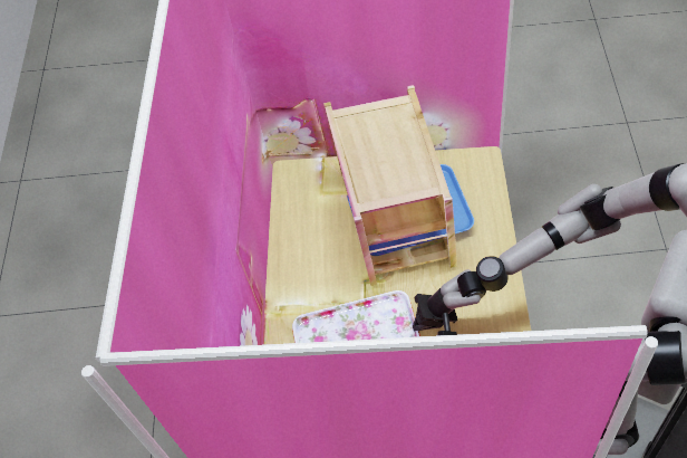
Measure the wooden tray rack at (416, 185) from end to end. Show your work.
Physical span ≈ 42.3 cm
Opposite edges: (374, 101), (417, 264)
Span in the image = √((417 − 374)² + (264 − 101)²) = 169 px
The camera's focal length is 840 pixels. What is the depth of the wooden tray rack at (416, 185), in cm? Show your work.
Distance = focal length × physical span / span in the image = 840 × 42.3 / 169 = 210.2 cm
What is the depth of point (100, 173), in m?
3.297
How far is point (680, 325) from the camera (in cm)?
151.0
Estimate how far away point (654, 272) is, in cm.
297.7
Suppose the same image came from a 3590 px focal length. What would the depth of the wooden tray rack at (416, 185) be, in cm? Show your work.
Distance = focal length × physical span / span in the image = 3590 × 42.3 / 169 = 898.6 cm
